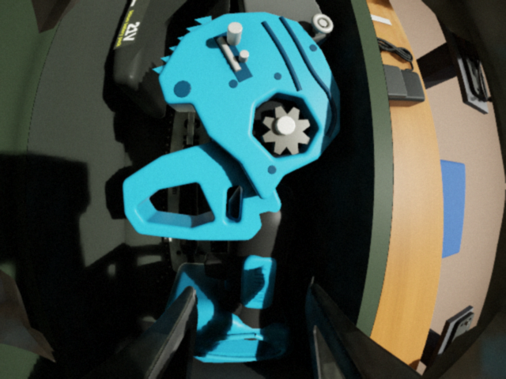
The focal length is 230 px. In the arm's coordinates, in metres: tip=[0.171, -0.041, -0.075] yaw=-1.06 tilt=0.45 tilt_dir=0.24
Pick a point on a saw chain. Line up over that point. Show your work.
Saw chain: at (159, 276)
Going straight down, the gripper lands at: (246, 276)
Offset right in the picture ≈ -0.071 m
Offset up in the picture ≈ -0.031 m
Picture right, in the arm's axes = (cos(yaw), sin(yaw)) = (cos(-1.06), sin(-1.06)) = (0.489, -0.872)
Picture up, in the arm's axes = (-sin(yaw), cos(yaw)) = (0.872, 0.489)
Move = offset right × picture right + offset up × picture up = -0.071 × (0.489, -0.872) + (-0.031) × (0.872, 0.489) = (-0.062, 0.047) m
New position = tip + move = (0.171, -0.041) + (-0.062, 0.047) = (0.109, 0.006) m
Length of the move = √((-0.062)² + 0.047²) = 0.078 m
Lined up before moving (within 0.02 m)? 0.078 ≥ 0.02, so no
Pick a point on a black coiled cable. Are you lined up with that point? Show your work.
Black coiled cable: at (406, 56)
Going straight down, the gripper lands at: (246, 276)
Offset right in the picture ≈ 0.209 m
Offset up in the picture ≈ 0.220 m
Picture right, in the arm's axes = (cos(yaw), sin(yaw)) = (cos(-1.06), sin(-1.06)) = (0.489, -0.872)
Picture up, in the arm's axes = (-sin(yaw), cos(yaw)) = (0.872, 0.489)
Move = offset right × picture right + offset up × picture up = 0.209 × (0.489, -0.872) + 0.220 × (0.872, 0.489) = (0.294, -0.075) m
New position = tip + move = (0.171, -0.041) + (0.294, -0.075) = (0.465, -0.116) m
Length of the move = √(0.294² + (-0.075)²) = 0.303 m
Lined up (within 0.02 m)? 0.303 ≥ 0.02, so no
